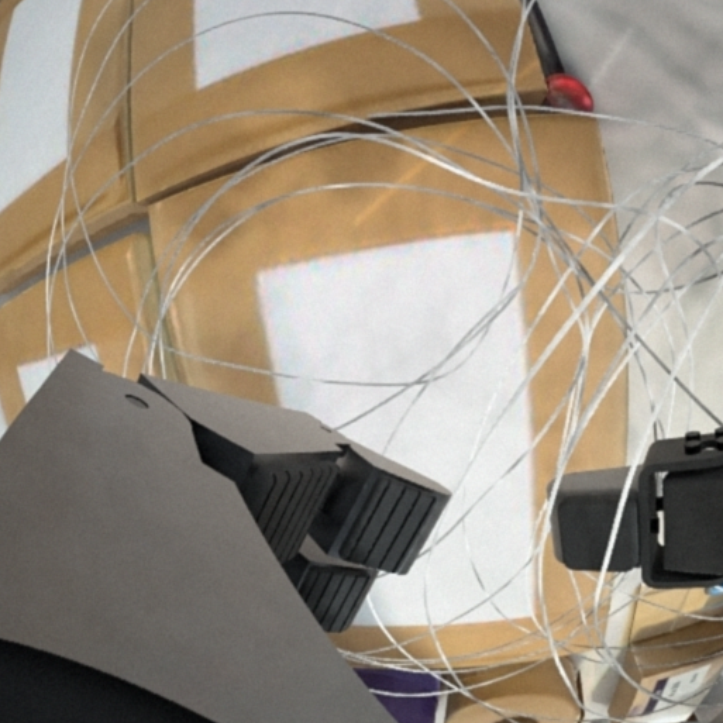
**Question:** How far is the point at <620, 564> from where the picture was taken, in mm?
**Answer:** 69

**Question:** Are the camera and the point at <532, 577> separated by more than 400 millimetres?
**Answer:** no

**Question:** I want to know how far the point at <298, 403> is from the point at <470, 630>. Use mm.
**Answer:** 184

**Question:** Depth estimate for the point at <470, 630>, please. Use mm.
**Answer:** 221

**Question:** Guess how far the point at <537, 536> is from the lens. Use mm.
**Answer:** 196

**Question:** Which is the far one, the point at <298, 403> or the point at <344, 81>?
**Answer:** point at <298, 403>

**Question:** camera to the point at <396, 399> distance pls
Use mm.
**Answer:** 195

